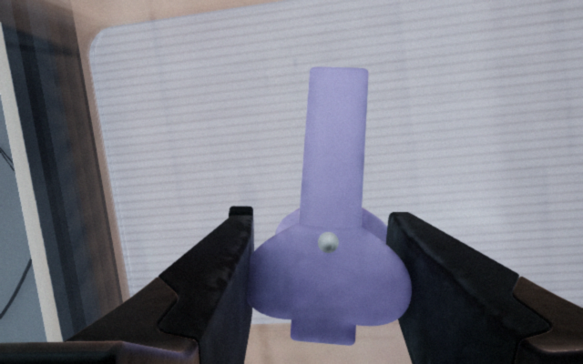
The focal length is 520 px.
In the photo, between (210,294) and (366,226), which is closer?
(210,294)

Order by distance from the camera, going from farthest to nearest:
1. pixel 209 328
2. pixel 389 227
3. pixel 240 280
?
pixel 389 227 > pixel 240 280 > pixel 209 328

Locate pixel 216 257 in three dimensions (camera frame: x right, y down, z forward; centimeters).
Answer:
(-1.2, 1.2, 8.4)

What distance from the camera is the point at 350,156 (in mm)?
99

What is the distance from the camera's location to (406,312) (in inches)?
3.79

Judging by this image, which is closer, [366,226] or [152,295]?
[152,295]

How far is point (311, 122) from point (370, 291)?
0.110ft

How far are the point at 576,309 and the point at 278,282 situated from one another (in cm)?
4.8

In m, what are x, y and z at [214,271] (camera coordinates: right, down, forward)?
(-0.012, 0.013, 0.078)

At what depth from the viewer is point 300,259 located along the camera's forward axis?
0.095 metres

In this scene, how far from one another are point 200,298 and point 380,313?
0.119 ft

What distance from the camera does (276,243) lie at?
0.096 meters

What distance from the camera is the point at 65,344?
0.037m

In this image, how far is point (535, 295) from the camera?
0.071 metres

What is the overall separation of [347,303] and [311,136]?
0.032 meters

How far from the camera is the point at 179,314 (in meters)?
0.065

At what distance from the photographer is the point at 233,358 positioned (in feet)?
0.273

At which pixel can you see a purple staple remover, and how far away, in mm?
[298, 275], 95 mm
